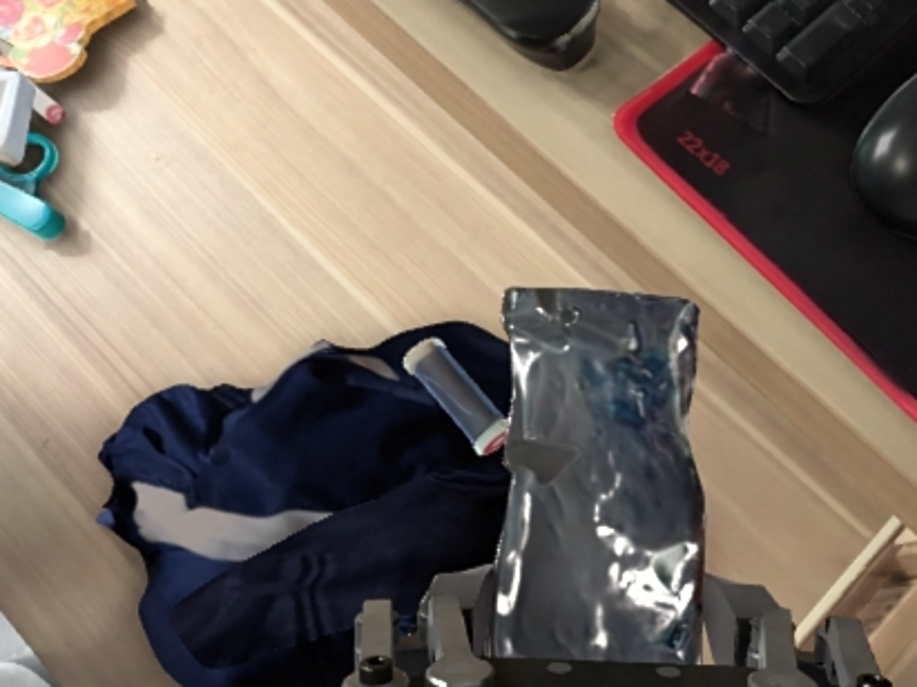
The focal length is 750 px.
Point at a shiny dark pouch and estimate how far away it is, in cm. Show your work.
Position in the image: (610, 565)
Endpoints: (511, 471), (700, 478)
Span in the image = sqrt((700 - 511)^2 + (478 - 471)^2) = 189 px
Real span ≈ 5.7 cm
Depth = focal length * real span / span in the image = 750 * 5.7 / 189 = 22.6 cm
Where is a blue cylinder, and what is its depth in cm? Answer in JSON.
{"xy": [429, 369], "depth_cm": 33.4}
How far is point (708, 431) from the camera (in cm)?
36.8
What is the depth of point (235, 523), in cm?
33.9
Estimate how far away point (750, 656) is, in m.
0.163
